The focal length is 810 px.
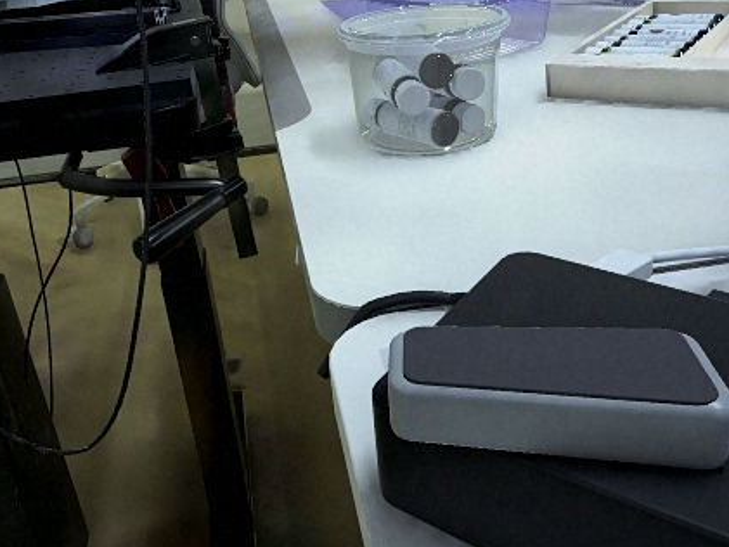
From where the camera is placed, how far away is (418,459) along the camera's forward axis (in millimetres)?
228

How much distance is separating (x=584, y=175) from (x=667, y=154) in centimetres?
6.2

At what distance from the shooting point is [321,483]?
52.38 inches

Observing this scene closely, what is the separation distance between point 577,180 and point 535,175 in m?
0.026

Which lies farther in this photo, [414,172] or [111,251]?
[111,251]

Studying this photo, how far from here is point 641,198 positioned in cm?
45.2

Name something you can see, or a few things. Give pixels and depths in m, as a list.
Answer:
- small rectangular block (451,400): 0.201 m
- clear plastic container (409,102): 0.529 m

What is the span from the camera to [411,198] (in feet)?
1.575

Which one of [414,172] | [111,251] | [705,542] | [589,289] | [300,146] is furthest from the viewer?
[111,251]

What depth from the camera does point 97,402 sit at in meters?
1.597

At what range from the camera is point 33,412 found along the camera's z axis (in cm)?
107.9

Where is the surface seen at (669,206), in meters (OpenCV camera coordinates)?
(0.162, -0.035, 0.438)

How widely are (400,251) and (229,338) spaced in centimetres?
141.6

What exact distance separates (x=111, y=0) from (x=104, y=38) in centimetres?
21.2

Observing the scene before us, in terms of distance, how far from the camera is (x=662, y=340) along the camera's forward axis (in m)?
0.210

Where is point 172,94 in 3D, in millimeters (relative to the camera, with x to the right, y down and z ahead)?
(-155, -144, 655)

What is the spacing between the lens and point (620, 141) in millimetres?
541

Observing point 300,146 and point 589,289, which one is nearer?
point 589,289
